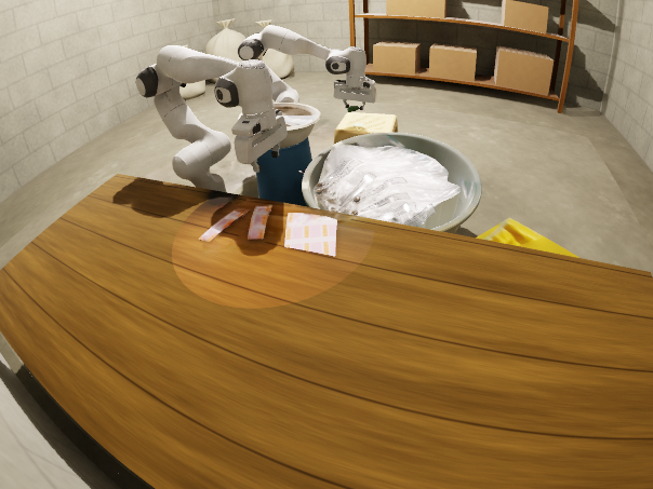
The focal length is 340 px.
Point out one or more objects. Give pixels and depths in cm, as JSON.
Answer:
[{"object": "pink checked sheet", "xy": [323, 231], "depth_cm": 78.6}, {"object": "round basin", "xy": [296, 137], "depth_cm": 122.1}, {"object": "long pink packet", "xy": [257, 213], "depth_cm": 85.8}]

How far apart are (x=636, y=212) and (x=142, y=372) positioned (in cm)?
210.3

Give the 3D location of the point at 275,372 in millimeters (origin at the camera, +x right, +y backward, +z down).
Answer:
(-84, -530, 209)

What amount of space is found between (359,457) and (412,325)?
250 millimetres

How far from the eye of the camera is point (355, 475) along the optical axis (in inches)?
15.54

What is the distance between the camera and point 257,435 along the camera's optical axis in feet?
1.468

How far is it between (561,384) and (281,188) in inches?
45.66

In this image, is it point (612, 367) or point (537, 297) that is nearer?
point (612, 367)

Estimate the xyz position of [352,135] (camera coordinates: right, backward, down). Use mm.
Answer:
(126, -1603, -527)

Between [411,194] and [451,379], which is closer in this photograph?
[451,379]

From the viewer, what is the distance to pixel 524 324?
1.803 feet

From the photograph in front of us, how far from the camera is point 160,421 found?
1.506ft

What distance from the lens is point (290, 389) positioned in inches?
19.93

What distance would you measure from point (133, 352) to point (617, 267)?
41.96 inches

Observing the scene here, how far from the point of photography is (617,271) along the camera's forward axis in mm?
604

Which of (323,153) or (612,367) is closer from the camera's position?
(612,367)

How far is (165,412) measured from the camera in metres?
0.472

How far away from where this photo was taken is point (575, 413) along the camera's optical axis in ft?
1.313
